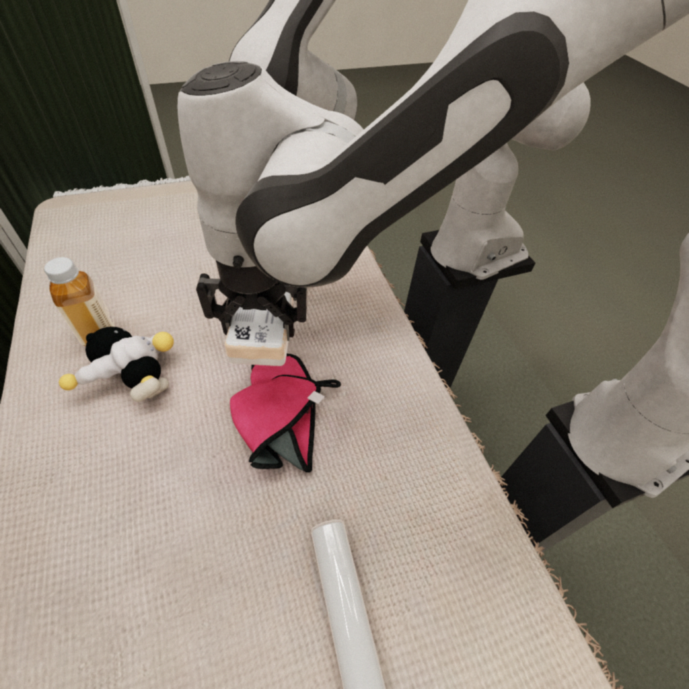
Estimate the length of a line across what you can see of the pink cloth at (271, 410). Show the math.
Actual size ≈ 13.8 cm
Opposite edges: (231, 397), (314, 425)
Size in pixels = √((314 - 231)² + (425 - 397)²) = 88 px
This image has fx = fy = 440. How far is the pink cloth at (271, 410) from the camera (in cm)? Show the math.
Distance from the camera = focal length × actual size / size in pixels = 440 × 13.8 / 88 = 69.0 cm
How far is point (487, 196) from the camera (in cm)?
83.3
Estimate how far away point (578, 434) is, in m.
0.700
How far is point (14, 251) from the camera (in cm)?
121.3
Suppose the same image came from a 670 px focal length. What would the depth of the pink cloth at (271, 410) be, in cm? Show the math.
Distance from the camera = focal length × actual size / size in pixels = 670 × 13.8 / 88 = 105.1 cm
